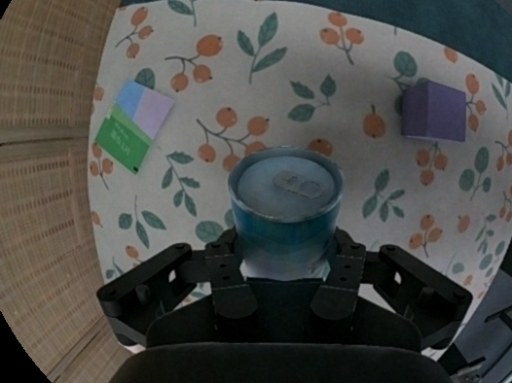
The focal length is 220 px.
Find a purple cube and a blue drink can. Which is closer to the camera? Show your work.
Purple cube: pixel (445, 114), depth: about 15.6 cm
Blue drink can: pixel (281, 231), depth: about 8.4 cm
Compare the depths: 8.4 < 15.6
Answer: blue drink can
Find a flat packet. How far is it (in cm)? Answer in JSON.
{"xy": [128, 127], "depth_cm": 21.8}
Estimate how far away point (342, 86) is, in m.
0.207
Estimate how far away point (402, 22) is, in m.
0.193
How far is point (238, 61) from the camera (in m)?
0.208
